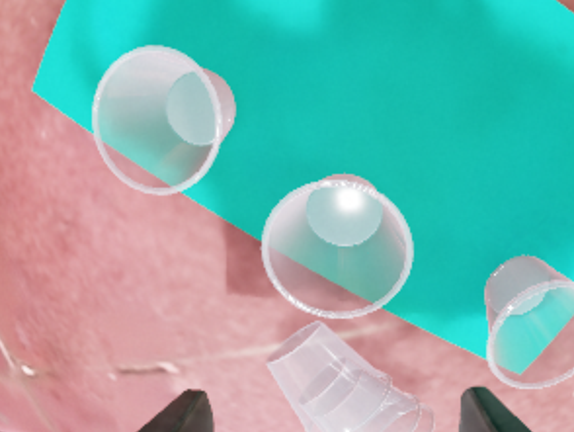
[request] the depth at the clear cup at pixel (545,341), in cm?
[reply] 13.5 cm.
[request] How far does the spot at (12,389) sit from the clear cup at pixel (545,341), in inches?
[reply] 11.9 in.
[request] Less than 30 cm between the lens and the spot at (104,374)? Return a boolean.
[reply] True
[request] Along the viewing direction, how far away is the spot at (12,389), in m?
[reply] 0.241 m.
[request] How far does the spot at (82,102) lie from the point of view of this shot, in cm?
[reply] 15.6 cm.
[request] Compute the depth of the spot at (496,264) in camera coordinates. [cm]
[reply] 14.7 cm.
